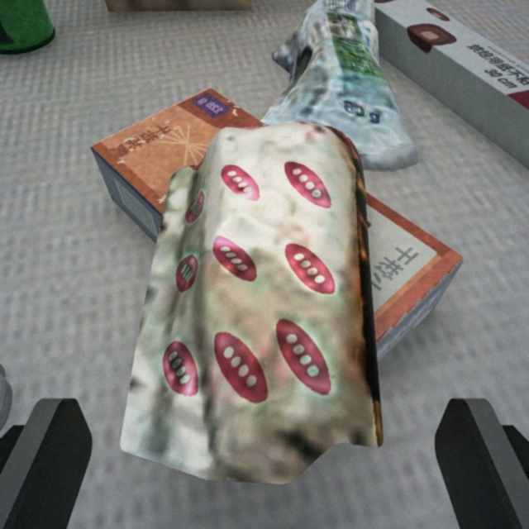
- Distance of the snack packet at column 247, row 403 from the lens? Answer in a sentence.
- It's 149 mm away.
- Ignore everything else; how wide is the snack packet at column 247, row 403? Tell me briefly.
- Maybe 96 mm.
